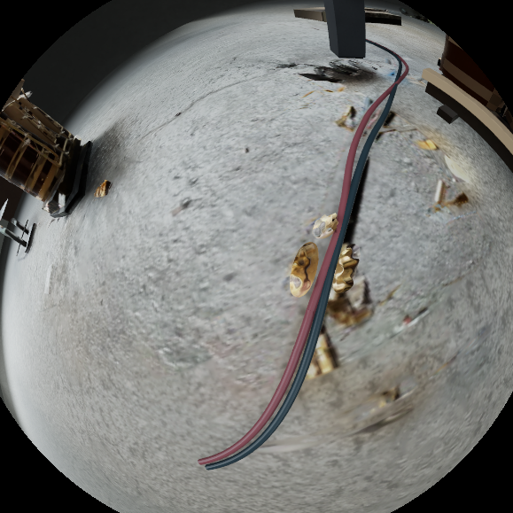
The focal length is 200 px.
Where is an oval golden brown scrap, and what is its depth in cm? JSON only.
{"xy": [307, 267], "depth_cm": 28.6}
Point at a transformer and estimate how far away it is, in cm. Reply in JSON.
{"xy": [55, 150], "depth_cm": 48.2}
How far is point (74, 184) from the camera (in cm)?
61.5
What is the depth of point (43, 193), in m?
0.494
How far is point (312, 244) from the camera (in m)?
0.295
